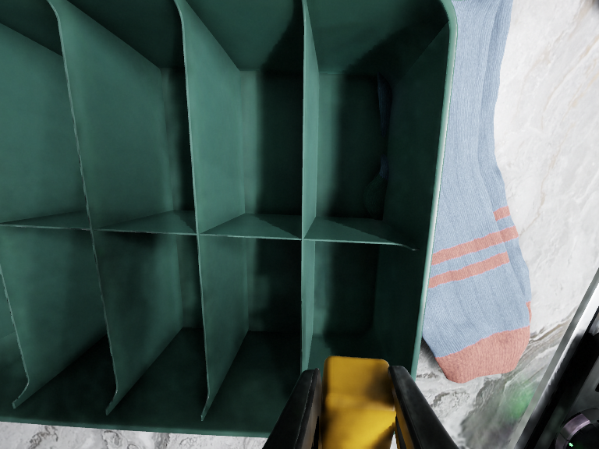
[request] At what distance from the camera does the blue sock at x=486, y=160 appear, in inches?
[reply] 7.0
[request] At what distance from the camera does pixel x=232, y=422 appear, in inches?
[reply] 6.3
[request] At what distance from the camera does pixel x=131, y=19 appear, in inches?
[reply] 5.8
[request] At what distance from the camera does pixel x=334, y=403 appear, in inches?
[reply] 3.1
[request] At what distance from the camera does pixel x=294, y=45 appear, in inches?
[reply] 6.0
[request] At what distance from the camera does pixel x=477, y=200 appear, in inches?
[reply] 7.1
